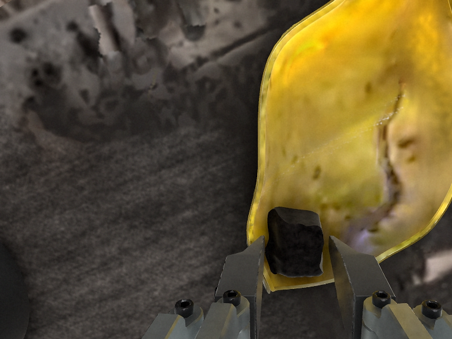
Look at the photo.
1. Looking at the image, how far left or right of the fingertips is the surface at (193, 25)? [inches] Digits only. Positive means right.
-1.8
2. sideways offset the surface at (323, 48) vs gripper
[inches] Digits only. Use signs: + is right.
0.4
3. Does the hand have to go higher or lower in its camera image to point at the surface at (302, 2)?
up
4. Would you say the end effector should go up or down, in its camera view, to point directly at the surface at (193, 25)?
up
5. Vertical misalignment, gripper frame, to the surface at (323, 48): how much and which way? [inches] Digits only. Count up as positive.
3.4
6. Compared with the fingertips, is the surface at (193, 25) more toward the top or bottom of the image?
top
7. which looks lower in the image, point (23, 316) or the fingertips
point (23, 316)
